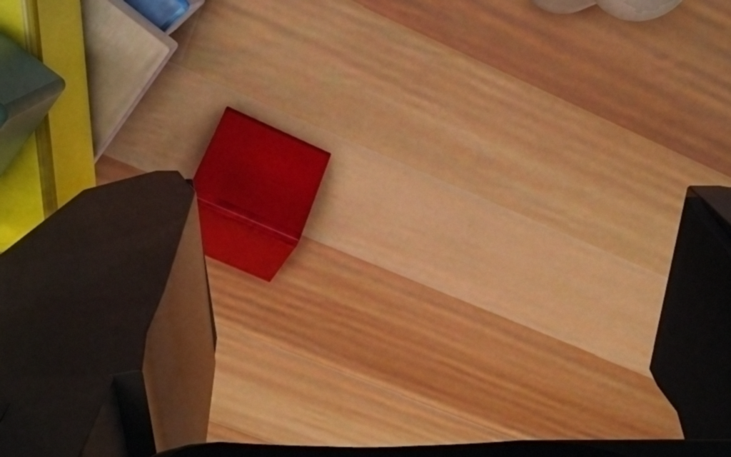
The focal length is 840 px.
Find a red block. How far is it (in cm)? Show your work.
Position in the image: (247, 232)
Opposite edges: (221, 262), (281, 130)
Apparent size = √((281 − 221)² + (262 − 130)²) = 145 px
Real size ≈ 3.8 cm
Distance = focal length × real size / apparent size = 840 × 3.8 / 145 = 22.0 cm
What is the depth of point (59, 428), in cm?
4.9
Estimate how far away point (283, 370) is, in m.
0.232
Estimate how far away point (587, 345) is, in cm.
23.5
